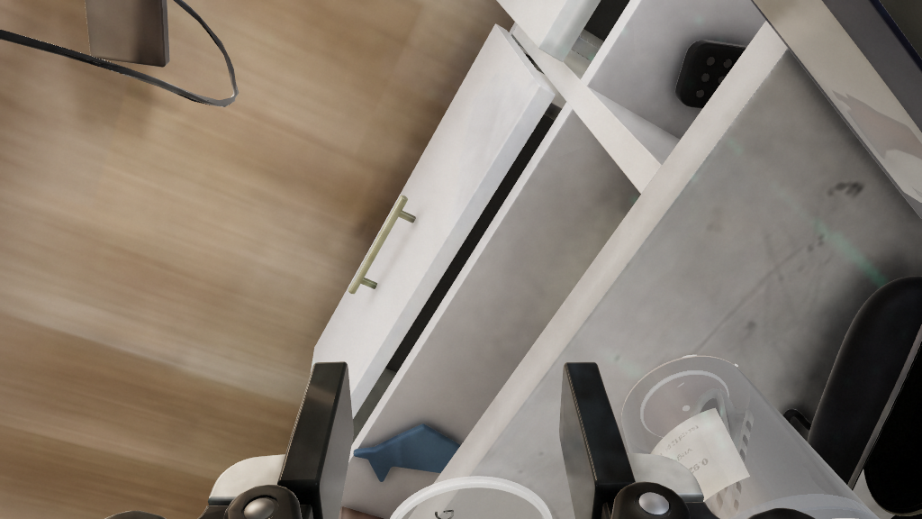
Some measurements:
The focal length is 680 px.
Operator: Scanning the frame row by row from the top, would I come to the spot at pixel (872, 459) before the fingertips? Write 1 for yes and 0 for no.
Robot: 0.
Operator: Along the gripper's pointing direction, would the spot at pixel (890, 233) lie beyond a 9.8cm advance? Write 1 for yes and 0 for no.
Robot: 1
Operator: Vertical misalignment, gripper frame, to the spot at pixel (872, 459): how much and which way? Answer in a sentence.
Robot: The gripper's vertical error to the spot at pixel (872, 459), expressed in its own frame, is 22.0cm down.
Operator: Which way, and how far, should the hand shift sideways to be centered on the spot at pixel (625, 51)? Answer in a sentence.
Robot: For the fingers to line up with the spot at pixel (625, 51), the hand should shift 12.7cm right.
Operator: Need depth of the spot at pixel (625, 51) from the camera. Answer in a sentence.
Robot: The spot at pixel (625, 51) lies at roughly 52.1cm from the camera.
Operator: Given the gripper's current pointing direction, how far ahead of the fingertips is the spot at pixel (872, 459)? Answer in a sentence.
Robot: Looking down the gripper's axis, the fingertips are behind the spot at pixel (872, 459) by 20.5cm.
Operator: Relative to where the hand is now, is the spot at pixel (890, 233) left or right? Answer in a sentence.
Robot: The spot at pixel (890, 233) is positioned to the gripper's right.
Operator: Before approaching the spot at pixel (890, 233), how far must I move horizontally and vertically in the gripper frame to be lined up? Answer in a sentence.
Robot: To center the spot at pixel (890, 233) on the tool axis, the gripper moves 24.3cm right and 6.7cm down.
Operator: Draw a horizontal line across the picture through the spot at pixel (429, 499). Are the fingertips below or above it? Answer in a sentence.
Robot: In the picture, the fingertips are above the spot at pixel (429, 499).
